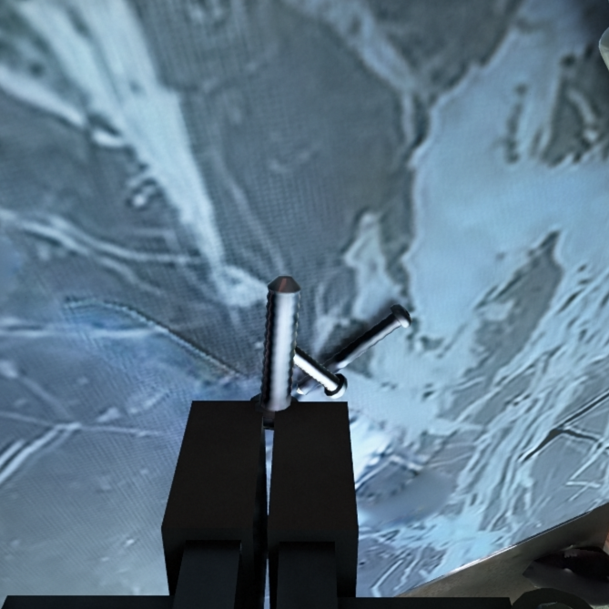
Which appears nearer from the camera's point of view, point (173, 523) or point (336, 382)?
point (173, 523)

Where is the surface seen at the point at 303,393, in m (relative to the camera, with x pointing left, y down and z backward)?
(0.000, 0.017, -0.139)

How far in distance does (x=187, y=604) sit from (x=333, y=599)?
1.0cm

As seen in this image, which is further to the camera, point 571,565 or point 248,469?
point 571,565

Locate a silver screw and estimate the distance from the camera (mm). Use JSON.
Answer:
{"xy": [280, 324], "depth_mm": 64}

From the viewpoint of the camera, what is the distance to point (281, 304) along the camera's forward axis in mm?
63

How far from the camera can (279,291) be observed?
0.206ft

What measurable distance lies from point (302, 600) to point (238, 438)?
0.018 meters

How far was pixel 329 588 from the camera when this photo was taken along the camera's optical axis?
5.0 centimetres

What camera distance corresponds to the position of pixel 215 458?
0.061 metres

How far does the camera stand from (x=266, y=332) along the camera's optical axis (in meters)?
0.065

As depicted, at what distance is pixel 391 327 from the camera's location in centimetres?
13.3

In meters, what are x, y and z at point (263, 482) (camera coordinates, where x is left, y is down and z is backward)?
(0.004, 0.017, -0.068)

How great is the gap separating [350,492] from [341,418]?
0.033 ft

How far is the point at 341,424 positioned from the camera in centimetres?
6.5

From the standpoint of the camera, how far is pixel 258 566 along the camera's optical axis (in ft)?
0.197

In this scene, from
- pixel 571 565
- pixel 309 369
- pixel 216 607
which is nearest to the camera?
pixel 216 607
